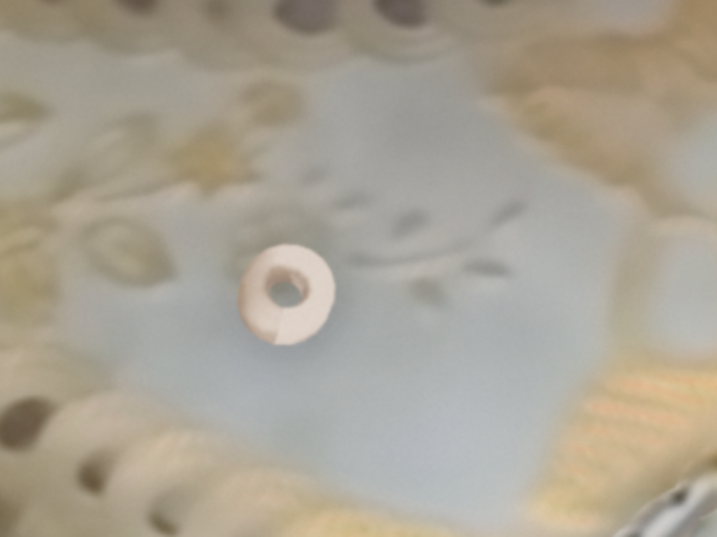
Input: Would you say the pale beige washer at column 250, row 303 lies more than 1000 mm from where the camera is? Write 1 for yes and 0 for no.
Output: 0
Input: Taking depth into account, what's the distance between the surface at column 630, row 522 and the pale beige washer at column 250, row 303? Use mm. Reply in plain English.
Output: Roughly 58 mm.
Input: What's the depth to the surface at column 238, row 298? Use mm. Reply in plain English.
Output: It's roughly 598 mm from the lens.
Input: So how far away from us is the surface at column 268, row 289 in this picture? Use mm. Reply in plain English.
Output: About 598 mm.
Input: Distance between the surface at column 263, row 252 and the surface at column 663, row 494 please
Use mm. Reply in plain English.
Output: 62 mm
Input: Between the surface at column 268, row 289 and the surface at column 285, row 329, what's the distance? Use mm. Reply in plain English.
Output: Close to 6 mm.
